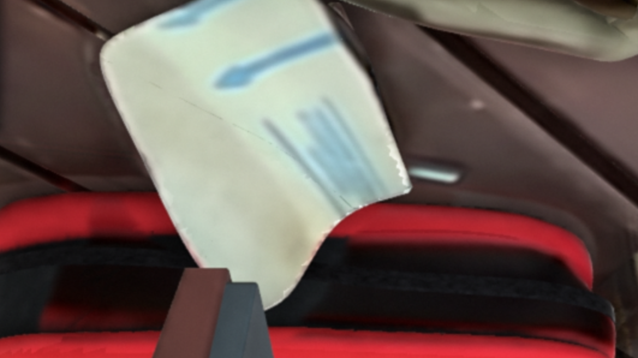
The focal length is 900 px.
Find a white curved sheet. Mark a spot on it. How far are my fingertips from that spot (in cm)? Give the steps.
Where the fingertips would meet: pixel (480, 331), depth ≈ 9.7 cm
White curved sheet: pixel (240, 121), depth ≈ 26.8 cm
Forward = object depth − fingertip depth = 26.8 − 9.7 = 17.1 cm
Right of the fingertips ≈ -6.4 cm
Down from the fingertips ≈ -4.6 cm
Distance = √(forward² + right² + down²) = √(17.1² + (-6.4)² + (-4.6)²) = 18.8 cm
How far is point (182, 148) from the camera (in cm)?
26.6
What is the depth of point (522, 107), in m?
0.282
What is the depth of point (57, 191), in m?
0.312
